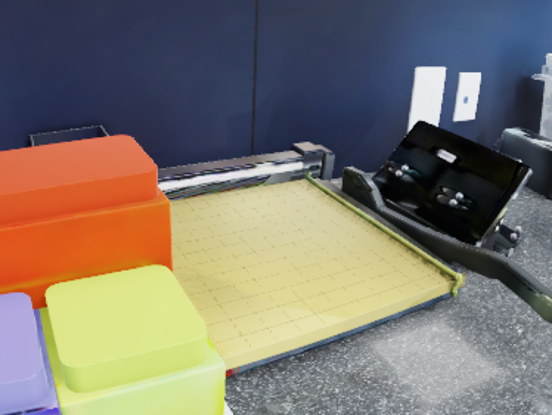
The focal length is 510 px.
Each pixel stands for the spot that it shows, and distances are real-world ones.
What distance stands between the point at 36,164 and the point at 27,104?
0.34 m

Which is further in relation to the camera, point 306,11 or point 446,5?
point 446,5

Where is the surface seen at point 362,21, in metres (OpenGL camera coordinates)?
(0.150, 0.312, -0.814)

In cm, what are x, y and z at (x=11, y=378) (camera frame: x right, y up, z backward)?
(-13.6, -9.1, -23.0)

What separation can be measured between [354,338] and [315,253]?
0.365 feet

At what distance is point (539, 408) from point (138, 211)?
0.41 meters

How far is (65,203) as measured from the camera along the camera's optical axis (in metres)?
0.30

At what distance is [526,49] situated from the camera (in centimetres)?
106.8

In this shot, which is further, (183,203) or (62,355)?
(183,203)

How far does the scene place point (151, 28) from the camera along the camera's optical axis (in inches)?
25.56

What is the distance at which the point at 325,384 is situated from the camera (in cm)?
45.5

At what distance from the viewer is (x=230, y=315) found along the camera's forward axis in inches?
18.32

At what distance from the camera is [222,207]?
67.3cm

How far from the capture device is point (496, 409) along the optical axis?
42.5 centimetres

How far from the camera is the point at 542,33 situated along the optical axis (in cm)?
108.0

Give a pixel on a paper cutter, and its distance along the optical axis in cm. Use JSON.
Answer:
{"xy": [309, 282], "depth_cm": 52.3}

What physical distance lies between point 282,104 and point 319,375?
468mm
